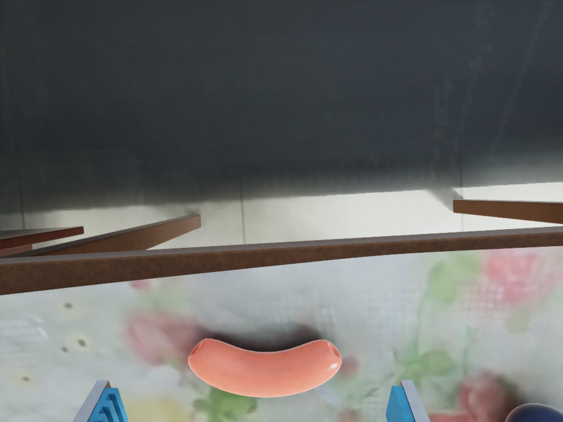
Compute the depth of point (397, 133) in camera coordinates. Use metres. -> 0.896 m
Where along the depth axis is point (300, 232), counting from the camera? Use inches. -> 35.8 in
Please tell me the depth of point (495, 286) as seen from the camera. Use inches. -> 6.2 in
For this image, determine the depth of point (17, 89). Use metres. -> 0.889 m
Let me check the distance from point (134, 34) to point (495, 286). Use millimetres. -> 1012 mm
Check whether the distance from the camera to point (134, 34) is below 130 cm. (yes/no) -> yes
